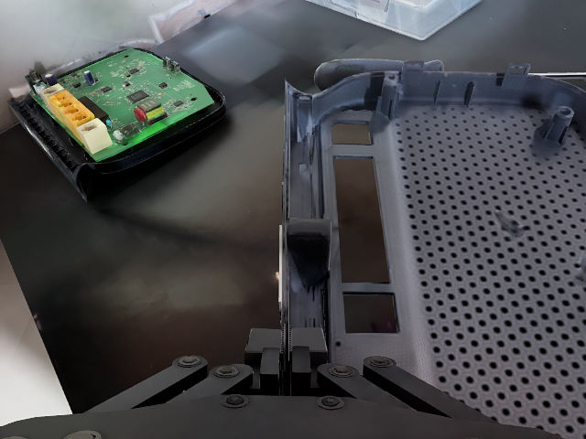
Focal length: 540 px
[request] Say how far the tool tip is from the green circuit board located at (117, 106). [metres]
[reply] ~0.324m.
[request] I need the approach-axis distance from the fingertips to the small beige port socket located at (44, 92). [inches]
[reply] ~11.2in.
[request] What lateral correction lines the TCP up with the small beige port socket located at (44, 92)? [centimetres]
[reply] Left by 19.1cm.
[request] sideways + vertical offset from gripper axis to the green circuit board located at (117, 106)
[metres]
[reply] Left by 0.134m and up by 0.080m.
